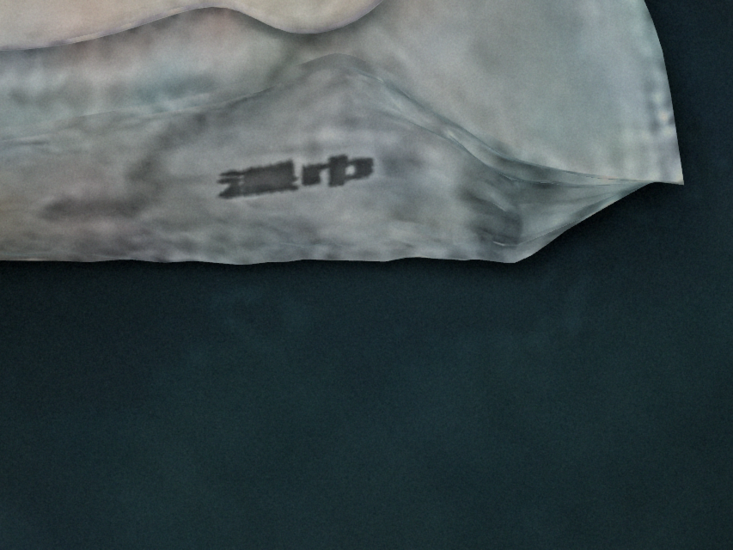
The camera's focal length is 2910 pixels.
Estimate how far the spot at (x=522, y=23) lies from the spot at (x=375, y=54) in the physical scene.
2.6 centimeters

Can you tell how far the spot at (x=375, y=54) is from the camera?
46.3 centimeters

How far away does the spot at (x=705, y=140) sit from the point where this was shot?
49.8 centimeters

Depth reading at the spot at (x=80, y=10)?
46.6 centimeters

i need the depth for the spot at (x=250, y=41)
46.6 centimeters

